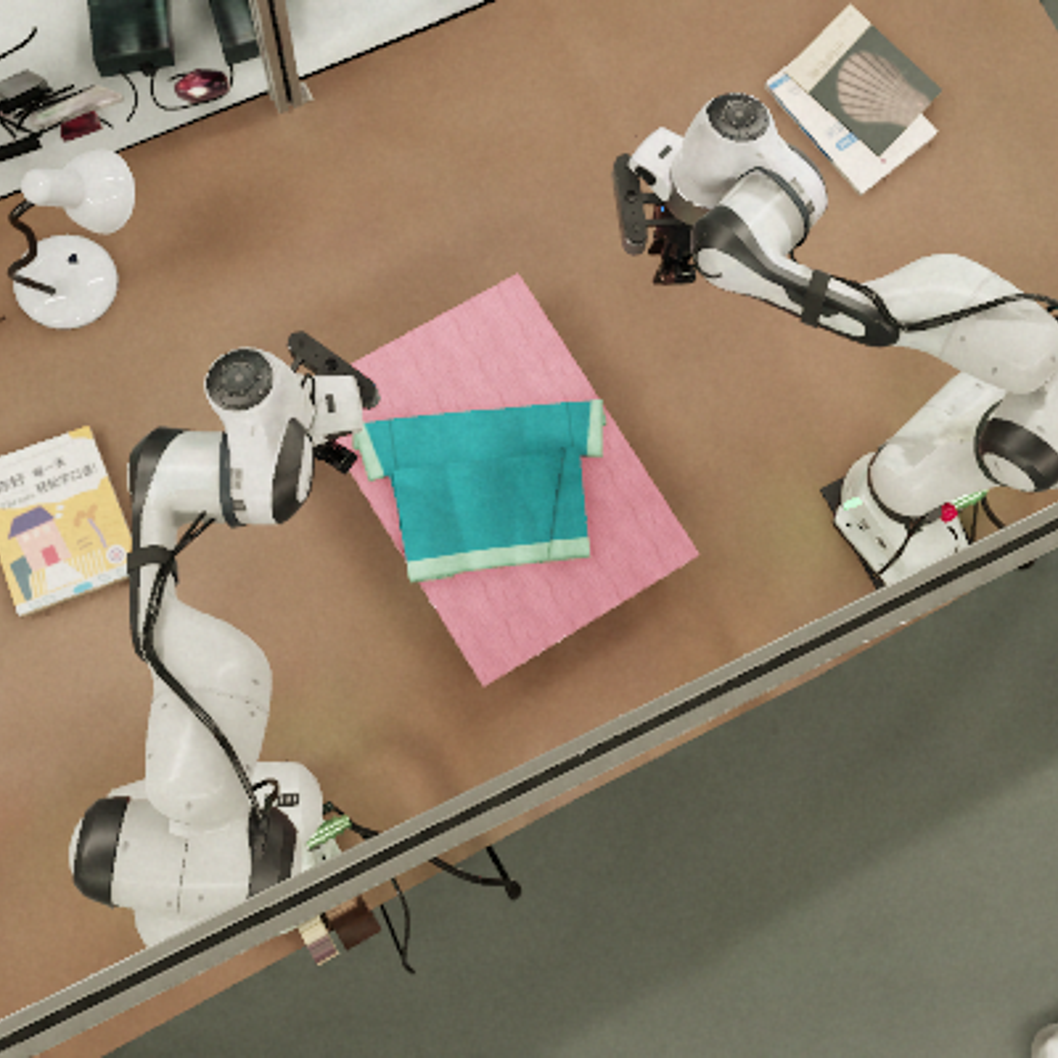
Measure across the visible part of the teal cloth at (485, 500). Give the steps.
Real size ≈ 23.1 cm
Edge pixels: (476, 410), (493, 568)
Size in the image = √((493 - 476)² + (568 - 410)²) = 159 px
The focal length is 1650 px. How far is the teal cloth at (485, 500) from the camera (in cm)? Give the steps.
Depth = focal length × real size / size in the image = 1650 × 23.1 / 159 = 239.7 cm
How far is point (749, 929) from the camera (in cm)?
306.8
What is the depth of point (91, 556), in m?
2.314
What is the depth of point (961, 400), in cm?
215.9
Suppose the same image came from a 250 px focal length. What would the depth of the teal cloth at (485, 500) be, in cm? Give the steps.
Depth = focal length × real size / size in the image = 250 × 23.1 / 159 = 36.3 cm
